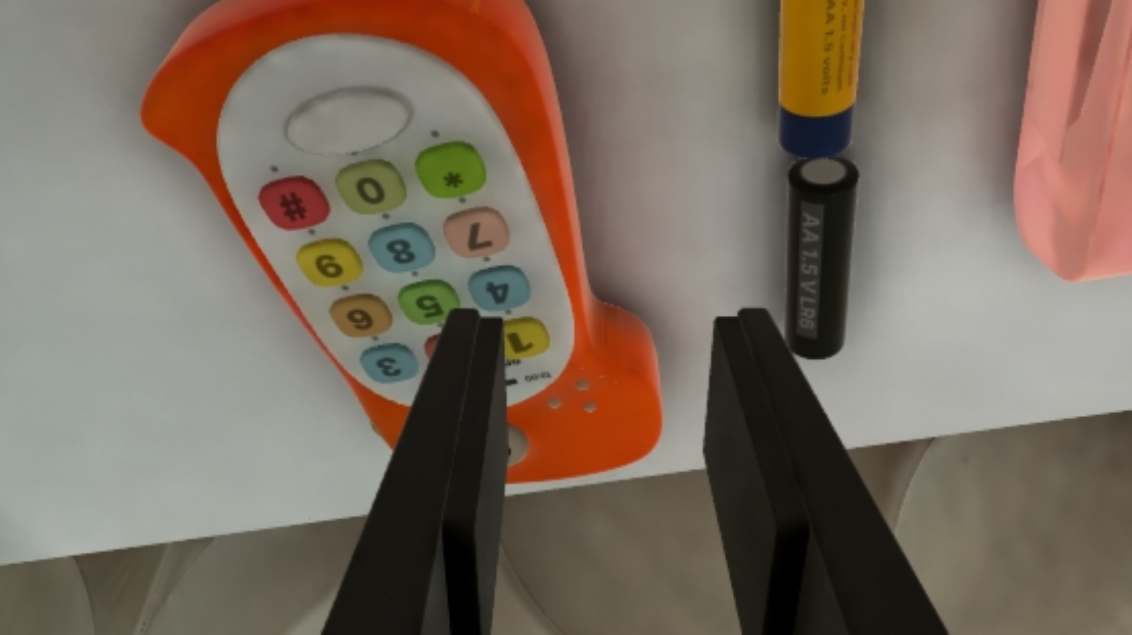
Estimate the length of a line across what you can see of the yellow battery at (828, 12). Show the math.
Physical span ~ 1.4 cm
Edges: (780, 11), (862, 14)
Span in the image = sqrt((862 - 780)**2 + (14 - 11)**2) = 82 px
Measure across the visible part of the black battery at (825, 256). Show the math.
Physical span ~ 1.4 cm
Edges: (785, 256), (851, 257)
Span in the image = sqrt((851 - 785)**2 + (257 - 256)**2) = 66 px
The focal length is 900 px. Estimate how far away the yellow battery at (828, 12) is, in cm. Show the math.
Depth = focal length * physical span / span in the image = 900 * 1.4 / 82 = 15.4 cm
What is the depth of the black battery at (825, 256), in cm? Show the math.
Depth = focal length * physical span / span in the image = 900 * 1.4 / 66 = 19.1 cm
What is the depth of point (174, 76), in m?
0.15
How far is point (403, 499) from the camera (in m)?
0.08
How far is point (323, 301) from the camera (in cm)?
18.2
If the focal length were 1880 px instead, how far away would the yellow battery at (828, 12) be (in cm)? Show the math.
Depth = focal length * physical span / span in the image = 1880 * 1.4 / 82 = 32.1 cm
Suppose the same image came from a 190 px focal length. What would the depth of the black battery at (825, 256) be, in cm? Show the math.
Depth = focal length * physical span / span in the image = 190 * 1.4 / 66 = 4.0 cm
